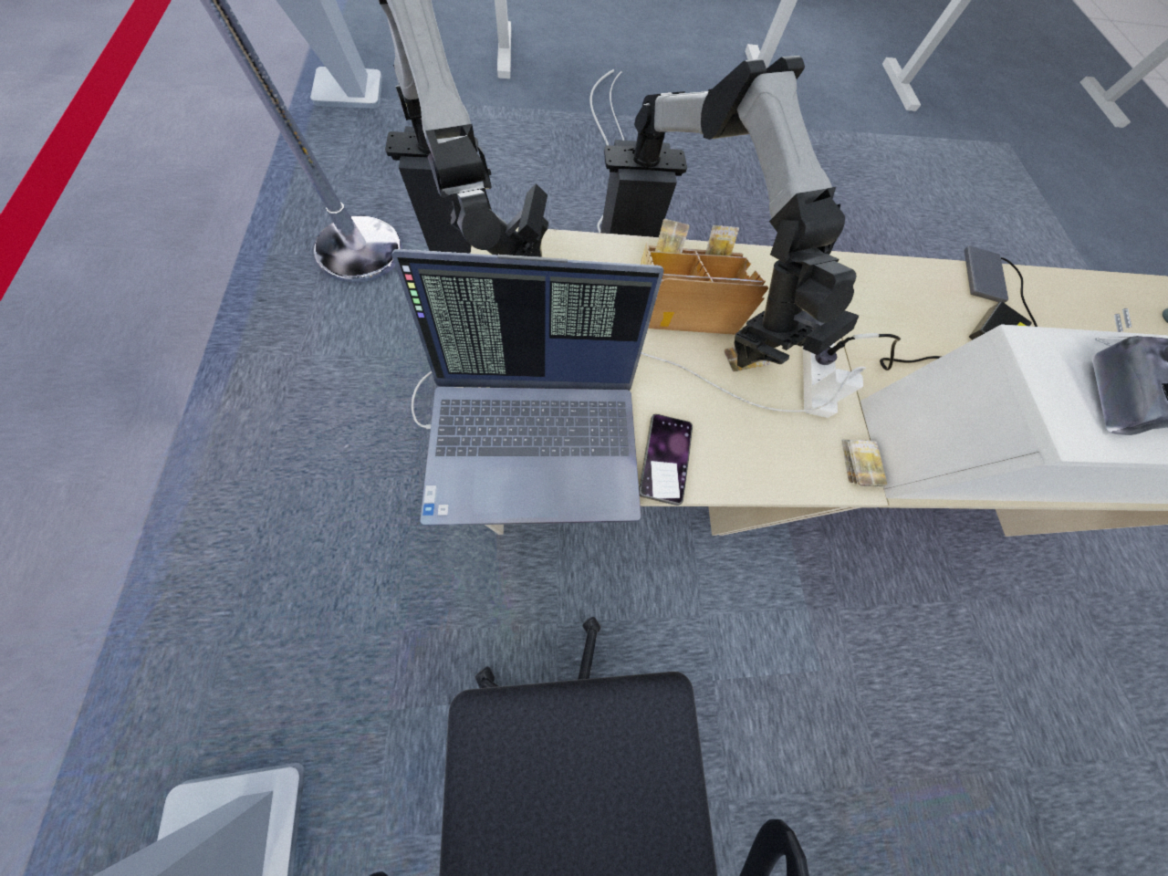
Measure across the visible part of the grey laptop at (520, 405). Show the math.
Physical span ≈ 39.3 cm
Edges: (514, 523), (528, 256)
Span in the image = sqrt((528 - 514)^2 + (523 - 256)^2) = 267 px
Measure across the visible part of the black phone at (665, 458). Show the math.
Physical span ≈ 8.0 cm
Edges: (644, 455), (688, 463)
Span in the image = sqrt((688 - 644)^2 + (463 - 455)^2) = 45 px
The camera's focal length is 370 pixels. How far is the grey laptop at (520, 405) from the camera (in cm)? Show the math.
Depth = focal length * physical span / span in the image = 370 * 39.3 / 267 = 54.5 cm
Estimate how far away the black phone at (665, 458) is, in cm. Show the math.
Depth = focal length * physical span / span in the image = 370 * 8.0 / 45 = 65.8 cm
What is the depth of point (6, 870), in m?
0.92
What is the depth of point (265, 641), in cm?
113.1
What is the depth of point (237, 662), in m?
1.11
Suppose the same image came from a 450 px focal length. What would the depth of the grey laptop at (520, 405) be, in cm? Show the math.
Depth = focal length * physical span / span in the image = 450 * 39.3 / 267 = 66.2 cm
